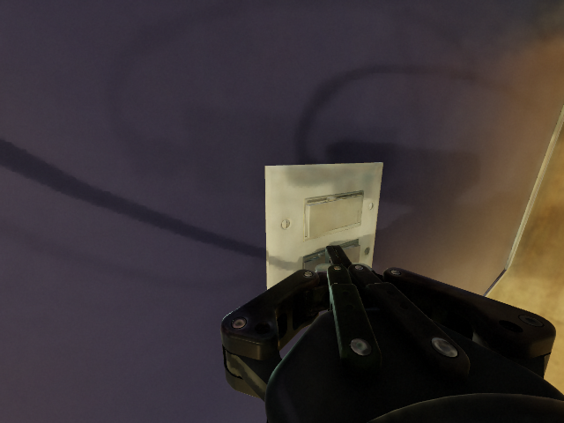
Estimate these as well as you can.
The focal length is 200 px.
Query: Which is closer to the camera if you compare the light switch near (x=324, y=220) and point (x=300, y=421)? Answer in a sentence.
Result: The light switch near (x=324, y=220) and point (x=300, y=421) differ in depth, and the closer of them is point (x=300, y=421).
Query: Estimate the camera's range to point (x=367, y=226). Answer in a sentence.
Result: Point (x=367, y=226) lies at roughly 19.5 centimeters from the camera.
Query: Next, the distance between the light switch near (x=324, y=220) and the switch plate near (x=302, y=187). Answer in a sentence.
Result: distance from the light switch near (x=324, y=220) to the switch plate near (x=302, y=187) is roughly 3.4 centimeters
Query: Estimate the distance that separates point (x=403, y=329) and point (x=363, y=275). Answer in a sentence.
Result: Between point (x=403, y=329) and point (x=363, y=275), the distance is 3.9 centimeters.
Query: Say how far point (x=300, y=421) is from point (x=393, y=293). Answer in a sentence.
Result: Measured in 3D, the distance from point (x=300, y=421) to point (x=393, y=293) is 6.0 centimeters.
